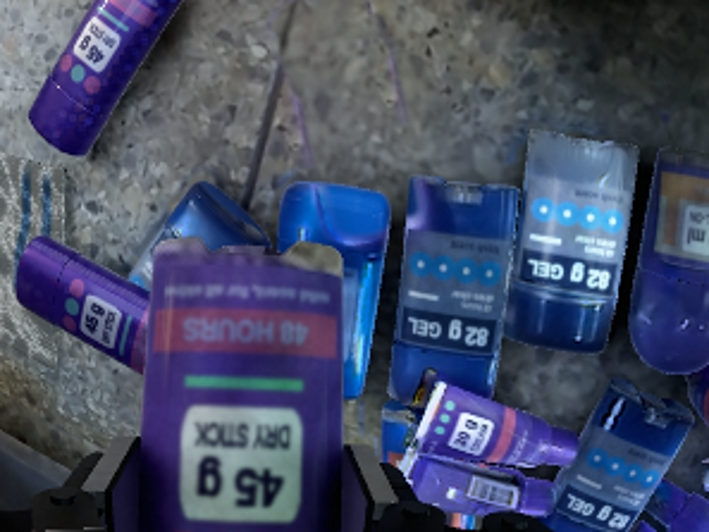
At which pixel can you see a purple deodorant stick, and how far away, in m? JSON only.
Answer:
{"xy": [120, 13], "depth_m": 0.318}

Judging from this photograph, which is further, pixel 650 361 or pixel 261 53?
pixel 261 53

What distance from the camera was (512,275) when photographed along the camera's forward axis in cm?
31.3

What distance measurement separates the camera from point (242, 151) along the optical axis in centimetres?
35.1

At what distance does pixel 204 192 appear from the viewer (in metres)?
0.338

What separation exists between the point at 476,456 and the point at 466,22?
0.769ft

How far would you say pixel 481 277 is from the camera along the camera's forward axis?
311mm

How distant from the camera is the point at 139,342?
33.6 cm

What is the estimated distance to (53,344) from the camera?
1.362 feet

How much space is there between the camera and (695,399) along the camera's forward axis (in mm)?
285

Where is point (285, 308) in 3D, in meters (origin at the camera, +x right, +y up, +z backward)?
(-0.017, -0.010, -0.145)

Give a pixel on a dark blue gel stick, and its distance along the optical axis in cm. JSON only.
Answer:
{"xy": [640, 435], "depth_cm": 30.7}

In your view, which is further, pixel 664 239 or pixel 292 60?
pixel 292 60

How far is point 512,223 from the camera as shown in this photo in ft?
1.002

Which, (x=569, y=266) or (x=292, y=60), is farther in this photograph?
(x=292, y=60)

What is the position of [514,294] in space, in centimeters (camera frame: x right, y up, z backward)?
(8.4, -1.4, -31.2)

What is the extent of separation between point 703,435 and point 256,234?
0.977ft

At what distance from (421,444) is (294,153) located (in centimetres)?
17.9

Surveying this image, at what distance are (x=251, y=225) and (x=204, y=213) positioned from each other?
0.029 m
